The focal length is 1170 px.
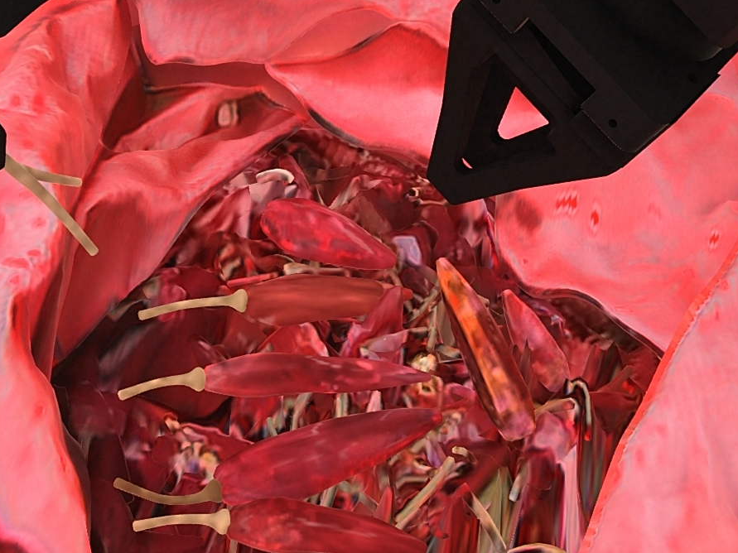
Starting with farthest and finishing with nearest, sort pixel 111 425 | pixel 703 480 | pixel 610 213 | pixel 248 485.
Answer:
1. pixel 610 213
2. pixel 111 425
3. pixel 248 485
4. pixel 703 480

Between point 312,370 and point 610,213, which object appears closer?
point 312,370

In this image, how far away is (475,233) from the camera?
1.906 feet

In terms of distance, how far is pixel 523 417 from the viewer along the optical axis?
0.521 metres

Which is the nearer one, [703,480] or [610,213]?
[703,480]

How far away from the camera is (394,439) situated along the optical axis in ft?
1.672

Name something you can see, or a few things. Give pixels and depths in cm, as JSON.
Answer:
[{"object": "red chili", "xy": [333, 301], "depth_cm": 53.4}, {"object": "mottled orange chili", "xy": [479, 335], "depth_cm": 52.9}, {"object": "forked tan stalk", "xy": [14, 167], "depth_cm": 35.4}]

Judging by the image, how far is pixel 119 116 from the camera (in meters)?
0.574

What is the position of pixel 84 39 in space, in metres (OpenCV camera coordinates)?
(-0.135, -0.112, 0.556)

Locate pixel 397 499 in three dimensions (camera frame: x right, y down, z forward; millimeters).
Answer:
(13, 98, 517)

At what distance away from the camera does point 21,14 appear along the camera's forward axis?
908 mm

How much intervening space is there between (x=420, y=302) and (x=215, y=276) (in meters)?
0.097

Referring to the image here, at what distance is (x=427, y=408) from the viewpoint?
1.711 ft

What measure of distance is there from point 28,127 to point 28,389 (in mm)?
112

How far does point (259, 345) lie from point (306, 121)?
11.4cm

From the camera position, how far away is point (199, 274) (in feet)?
1.789

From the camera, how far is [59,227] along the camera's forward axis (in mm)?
454

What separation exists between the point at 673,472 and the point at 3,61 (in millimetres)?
343
